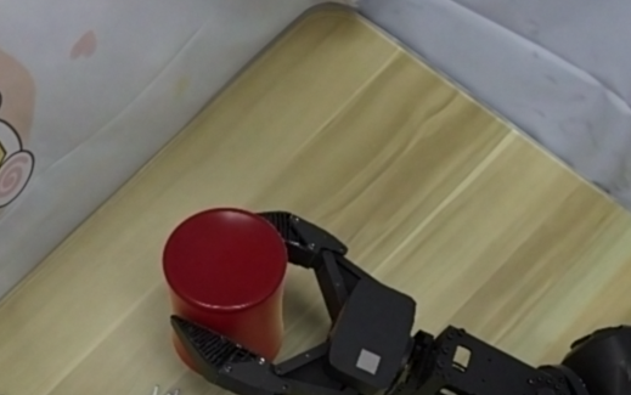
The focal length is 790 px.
Query: Depth of the red cup at <247, 259> from the viewer?
Result: 56.4 cm
Query: What's the range from the camera to point <95, 362>?
Result: 74.8 cm
Query: I want to know how far point <293, 340> is from the camera.
Result: 77.1 cm
Query: In terms of distance to the camera, which is greater: point <119, 340> or point <208, 230>?
Result: point <119, 340>
Query: How far away does point <262, 293> sit from the point where this was shot?
Result: 54.7 cm
